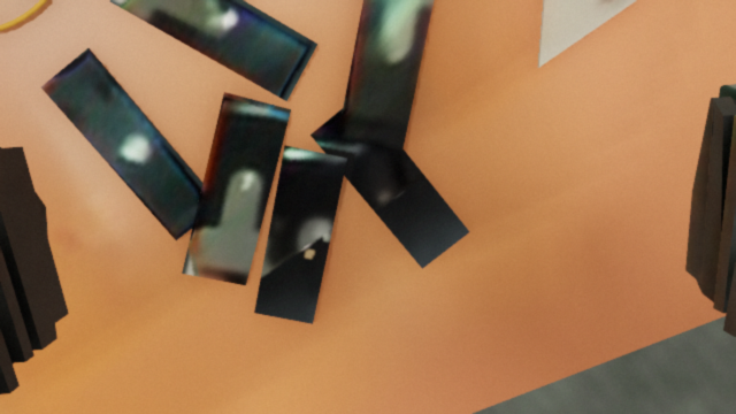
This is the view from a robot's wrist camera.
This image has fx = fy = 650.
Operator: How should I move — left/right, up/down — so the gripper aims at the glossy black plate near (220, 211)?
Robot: left by 4.5 centimetres and down by 5.4 centimetres
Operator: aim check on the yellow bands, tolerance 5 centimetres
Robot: no
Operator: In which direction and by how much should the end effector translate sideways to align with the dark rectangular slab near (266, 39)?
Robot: left by 2.8 centimetres
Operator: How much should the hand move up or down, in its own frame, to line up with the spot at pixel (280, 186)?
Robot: down by 4.6 centimetres
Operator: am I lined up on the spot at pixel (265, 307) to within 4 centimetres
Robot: no
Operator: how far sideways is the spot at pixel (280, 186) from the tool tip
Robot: left by 2.5 centimetres
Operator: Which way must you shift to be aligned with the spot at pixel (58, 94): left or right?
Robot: left
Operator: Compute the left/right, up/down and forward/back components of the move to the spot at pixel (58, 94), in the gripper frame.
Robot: left by 9.5 centimetres, down by 1.6 centimetres and forward by 13.5 centimetres
